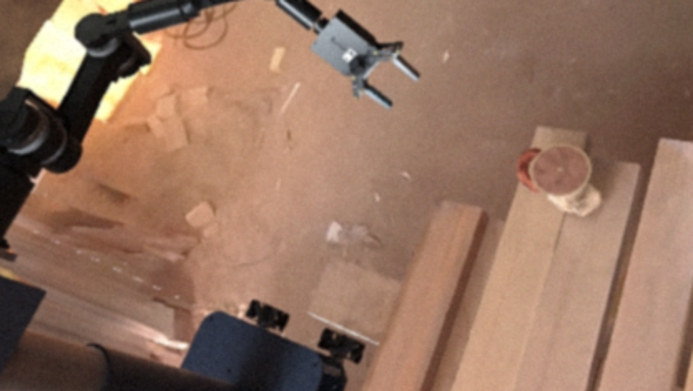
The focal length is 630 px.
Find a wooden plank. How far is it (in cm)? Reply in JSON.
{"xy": [404, 365], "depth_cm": 106.4}
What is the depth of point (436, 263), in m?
1.138
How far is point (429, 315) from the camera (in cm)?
109.2
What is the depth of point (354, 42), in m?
1.230
